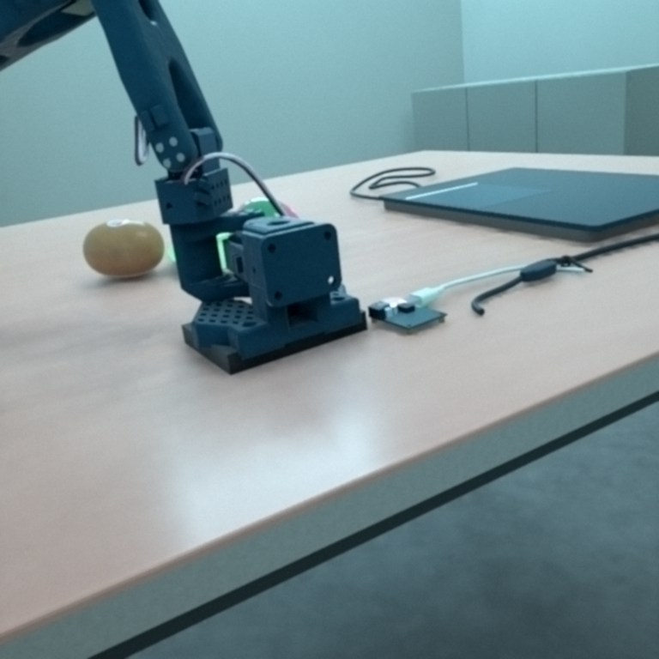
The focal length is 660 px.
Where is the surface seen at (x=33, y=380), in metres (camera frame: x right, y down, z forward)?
(-0.189, 0.033, 0.424)

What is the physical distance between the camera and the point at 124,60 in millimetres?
385

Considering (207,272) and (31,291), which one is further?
(31,291)

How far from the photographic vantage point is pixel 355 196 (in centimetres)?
94.4

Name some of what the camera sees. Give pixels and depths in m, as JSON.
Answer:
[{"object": "circuit board", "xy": [413, 315], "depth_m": 0.438}, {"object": "brown kiwi", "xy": [120, 253], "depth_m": 0.629}, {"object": "black cable adapter", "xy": [530, 274], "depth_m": 0.483}, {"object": "black laptop", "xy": [584, 196], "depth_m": 0.686}]

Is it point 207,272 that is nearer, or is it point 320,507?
point 320,507

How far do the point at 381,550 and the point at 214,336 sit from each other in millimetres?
1082

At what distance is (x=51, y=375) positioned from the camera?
0.428m

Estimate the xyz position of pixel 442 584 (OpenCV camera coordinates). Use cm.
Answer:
(21.4, 48.4, 125.9)

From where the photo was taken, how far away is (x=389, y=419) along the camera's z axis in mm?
320

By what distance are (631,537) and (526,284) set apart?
41.17 inches

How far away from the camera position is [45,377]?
16.80 inches

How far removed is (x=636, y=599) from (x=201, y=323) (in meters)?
1.092

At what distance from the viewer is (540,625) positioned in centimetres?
114.1

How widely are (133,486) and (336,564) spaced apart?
1.139 m

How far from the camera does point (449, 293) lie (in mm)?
494

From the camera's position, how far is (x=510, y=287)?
1.574 feet

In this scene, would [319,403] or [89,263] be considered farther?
[89,263]
